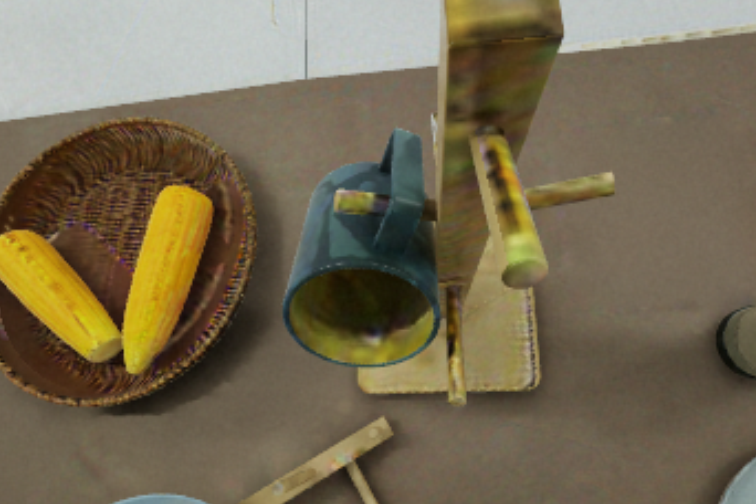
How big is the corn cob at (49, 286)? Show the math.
Real size ≈ 14.9 cm
Edge pixels: (0, 236), (116, 353)
Apparent size = √((116 - 0)² + (353 - 236)²) = 165 px
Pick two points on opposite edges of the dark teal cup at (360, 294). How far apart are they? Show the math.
Real size ≈ 11.7 cm
Edge pixels: (349, 163), (366, 366)
Apparent size = √((366 - 349)² + (366 - 163)²) = 204 px
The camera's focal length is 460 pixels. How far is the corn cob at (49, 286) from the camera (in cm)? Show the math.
Distance from the camera = focal length · real size / apparent size = 460 · 14.9 / 165 = 41.5 cm
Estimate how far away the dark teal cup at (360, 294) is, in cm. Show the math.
Distance from the camera = focal length · real size / apparent size = 460 · 11.7 / 204 = 26.4 cm
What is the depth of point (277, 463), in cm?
41.1
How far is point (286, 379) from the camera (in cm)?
42.7
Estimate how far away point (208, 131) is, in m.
0.497
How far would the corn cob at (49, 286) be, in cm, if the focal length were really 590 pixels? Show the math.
Distance from the camera = focal length · real size / apparent size = 590 · 14.9 / 165 = 53.3 cm
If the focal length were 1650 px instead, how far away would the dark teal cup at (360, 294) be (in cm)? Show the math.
Distance from the camera = focal length · real size / apparent size = 1650 · 11.7 / 204 = 94.6 cm
